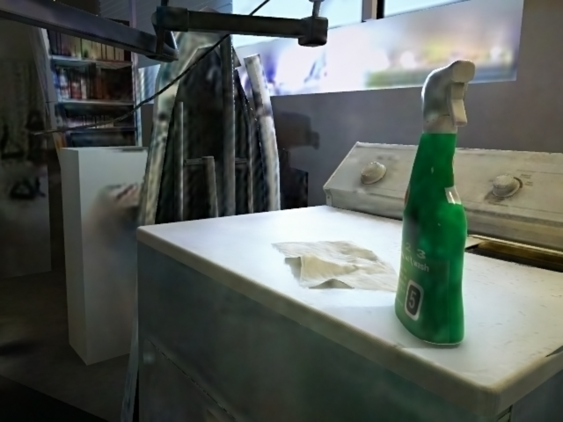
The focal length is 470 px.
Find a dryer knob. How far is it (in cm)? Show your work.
Location: (375, 175)
Edge pixels: (361, 173), (385, 173)
Size in the image = 385 - 361 = 24 px
True size ≈ 5.6 cm
Depth = focal length · true size / size in the image = 470 · 5.6 / 24 = 109.7 cm
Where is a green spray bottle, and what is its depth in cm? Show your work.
Location: (441, 229)
Edge pixels: (428, 342), (434, 133)
Size in the image = √((434 - 428)² + (342 - 133)²) = 209 px
True size ≈ 20.2 cm
Depth = focal length · true size / size in the image = 470 · 20.2 / 209 = 45.4 cm
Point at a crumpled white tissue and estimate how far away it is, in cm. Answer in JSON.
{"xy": [328, 263], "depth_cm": 67.3}
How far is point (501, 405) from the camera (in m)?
0.380
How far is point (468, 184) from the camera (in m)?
0.961
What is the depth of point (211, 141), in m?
1.414
